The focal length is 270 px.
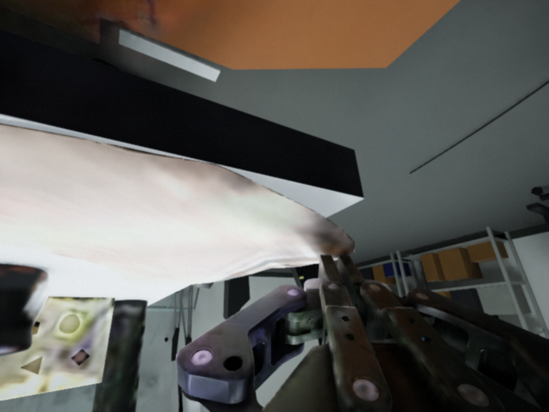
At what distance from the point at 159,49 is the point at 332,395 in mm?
892

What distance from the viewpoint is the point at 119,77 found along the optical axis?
9.4 centimetres

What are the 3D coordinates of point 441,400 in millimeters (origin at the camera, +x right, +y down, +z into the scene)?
(41, 48, 67)

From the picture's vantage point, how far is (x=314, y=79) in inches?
34.55

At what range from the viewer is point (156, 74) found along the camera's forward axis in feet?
2.712

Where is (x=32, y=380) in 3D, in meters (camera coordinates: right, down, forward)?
(-0.360, 0.259, 0.403)

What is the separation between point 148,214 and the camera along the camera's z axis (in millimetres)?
126

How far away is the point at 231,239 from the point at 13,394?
0.473 m

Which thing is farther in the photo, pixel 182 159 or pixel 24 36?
pixel 24 36

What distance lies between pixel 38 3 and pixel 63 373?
0.783 metres

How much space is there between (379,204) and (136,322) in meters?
1.729

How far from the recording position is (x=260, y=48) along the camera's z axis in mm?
755

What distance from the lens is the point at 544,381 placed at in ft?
0.247

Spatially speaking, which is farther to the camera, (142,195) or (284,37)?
(284,37)

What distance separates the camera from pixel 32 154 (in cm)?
8.3

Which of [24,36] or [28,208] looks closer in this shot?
[28,208]

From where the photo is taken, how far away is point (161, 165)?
0.304 feet
